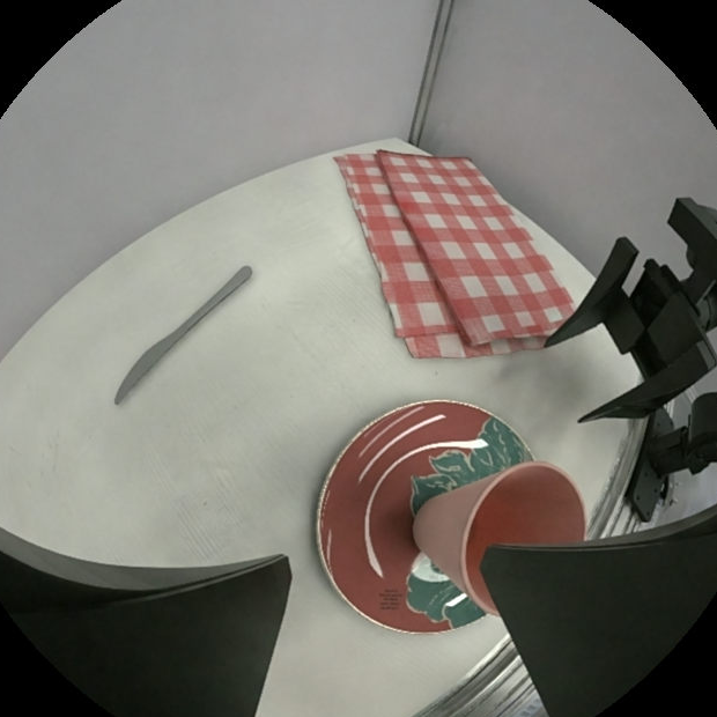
Prompt: Tell me how far it is between the grey table knife located at (234,281) and pixel (375,169). Use millimeters.
Response: 346 millimetres.

Prompt: Along the camera's viewing axis, how much farther is pixel (341,211) than pixel (155,540) (millimeters)?
Response: 211 millimetres.

Prompt: Need the closer of pixel (407,615) and the grey table knife located at (234,281) to the camera.
Response: Pixel (407,615).

Prompt: Estimate the extra distance from the camera to pixel (346,184) compared with pixel (350,642). Use millimeters.
Response: 261 millimetres.

Prompt: Can you tell how far pixel (375,169) is from the camera (millimeters)?
Response: 468 millimetres.

Prompt: Distance of pixel (172,259) from the lens (millimeters)?
Response: 336 millimetres.

